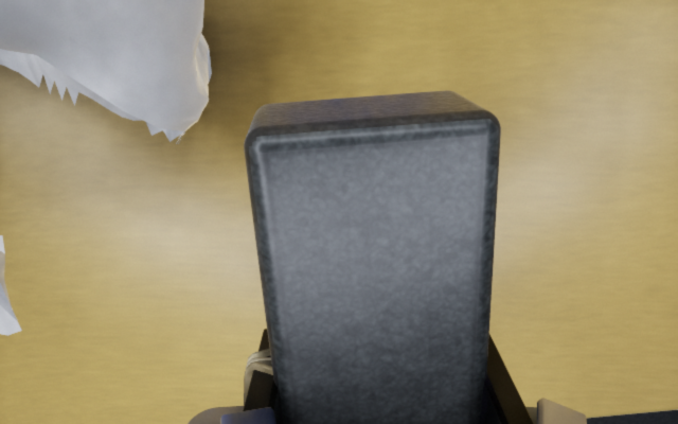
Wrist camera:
Question: How far is the dark grey eraser at <394, 290> from me, looking through this camera? Answer in a sentence.
Answer: I'd say 0.108 meters.

Question: What distance separates the surface at <43, 262> from the camera? Tell me briefly.
Answer: Maybe 0.235 meters.

Question: Between the dark grey eraser at <394, 290> and the surface at <195, 282>, what's the distance? Answer in a sentence.
Answer: My estimate is 0.153 meters.

Question: Tell me which of the surface at <643, 398> and the surface at <422, 406> sits nearer to the lens. Answer in a sentence.
Answer: That's the surface at <422, 406>.

